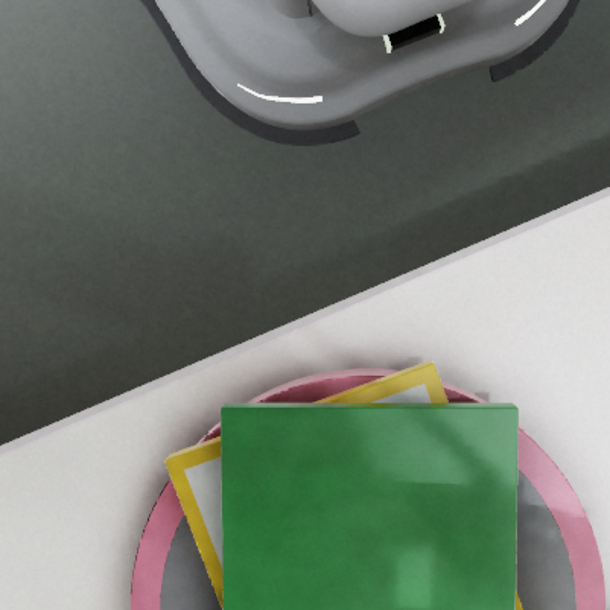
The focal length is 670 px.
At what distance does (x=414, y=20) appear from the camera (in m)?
0.601

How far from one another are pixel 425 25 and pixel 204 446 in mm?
707

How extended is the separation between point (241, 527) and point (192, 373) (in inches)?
1.30

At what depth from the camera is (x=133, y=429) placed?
0.466 ft

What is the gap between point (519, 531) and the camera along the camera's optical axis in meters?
0.129

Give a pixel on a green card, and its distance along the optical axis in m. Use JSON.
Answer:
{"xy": [330, 590], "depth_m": 0.124}

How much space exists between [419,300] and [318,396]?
0.028 metres

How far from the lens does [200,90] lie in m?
0.850

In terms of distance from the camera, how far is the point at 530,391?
0.135 m

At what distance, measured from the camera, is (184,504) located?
129 mm

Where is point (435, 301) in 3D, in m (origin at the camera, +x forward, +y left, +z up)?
(0.135, -0.027, 0.001)

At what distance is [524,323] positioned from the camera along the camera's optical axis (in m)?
0.134

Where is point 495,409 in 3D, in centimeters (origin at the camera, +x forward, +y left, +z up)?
(11.9, -3.5, -1.9)

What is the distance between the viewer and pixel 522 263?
0.133 meters
